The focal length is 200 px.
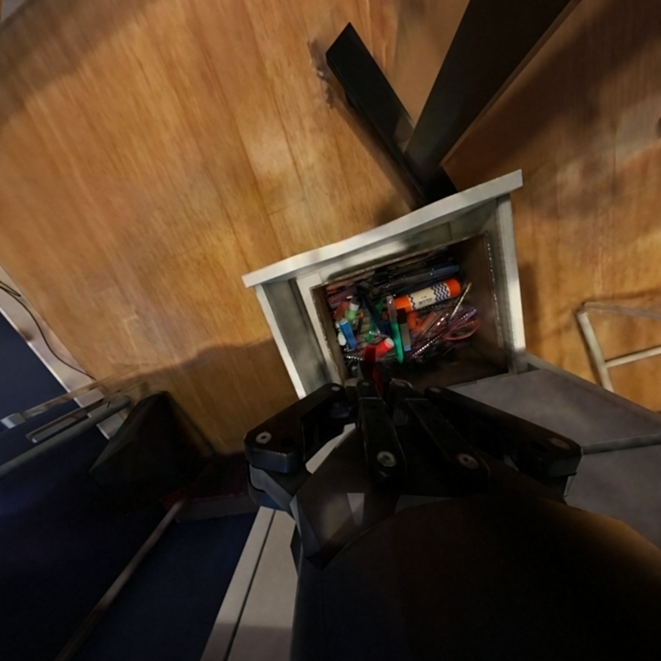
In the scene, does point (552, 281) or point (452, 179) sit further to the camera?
point (552, 281)

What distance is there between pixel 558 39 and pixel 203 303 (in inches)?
49.12

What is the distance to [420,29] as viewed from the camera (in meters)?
0.517

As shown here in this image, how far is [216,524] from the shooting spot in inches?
39.16

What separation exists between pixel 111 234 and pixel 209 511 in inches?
52.84

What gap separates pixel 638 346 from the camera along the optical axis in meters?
0.661

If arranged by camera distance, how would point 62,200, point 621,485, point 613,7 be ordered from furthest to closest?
point 62,200 > point 613,7 > point 621,485

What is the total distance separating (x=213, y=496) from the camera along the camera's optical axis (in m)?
1.107

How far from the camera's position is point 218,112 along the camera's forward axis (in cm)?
61.6

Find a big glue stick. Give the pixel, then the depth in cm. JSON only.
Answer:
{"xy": [430, 293], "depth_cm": 30.4}

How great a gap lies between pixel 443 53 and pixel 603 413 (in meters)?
0.861

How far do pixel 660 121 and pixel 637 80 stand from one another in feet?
0.383

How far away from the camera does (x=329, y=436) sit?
110mm

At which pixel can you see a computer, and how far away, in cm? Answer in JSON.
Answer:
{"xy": [153, 437], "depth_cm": 80.7}

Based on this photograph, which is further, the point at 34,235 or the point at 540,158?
the point at 34,235

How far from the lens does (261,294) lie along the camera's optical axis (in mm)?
280

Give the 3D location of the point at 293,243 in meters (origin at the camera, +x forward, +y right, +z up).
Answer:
(0.696, -0.127, 0.297)

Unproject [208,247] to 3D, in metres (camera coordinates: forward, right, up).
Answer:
(0.733, -0.440, 0.299)

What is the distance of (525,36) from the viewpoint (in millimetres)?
189
